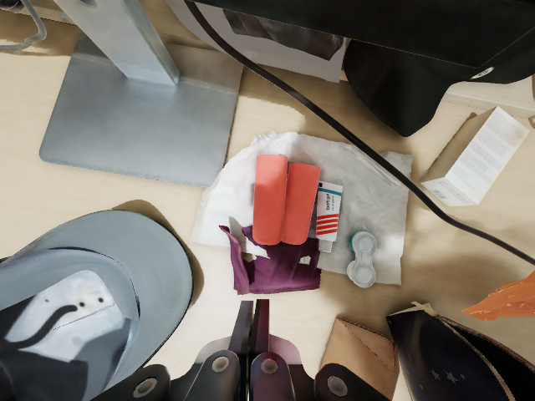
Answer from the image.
Distance (the small box located at <475, 145>, the small toothpaste located at <328, 220>):
207 millimetres.
the small toothpaste located at <328, 220> physical width:
28 millimetres.
the red case located at <272, 195> span across:
39 millimetres.
object length the red case located at <272, 195>:
112 millimetres.
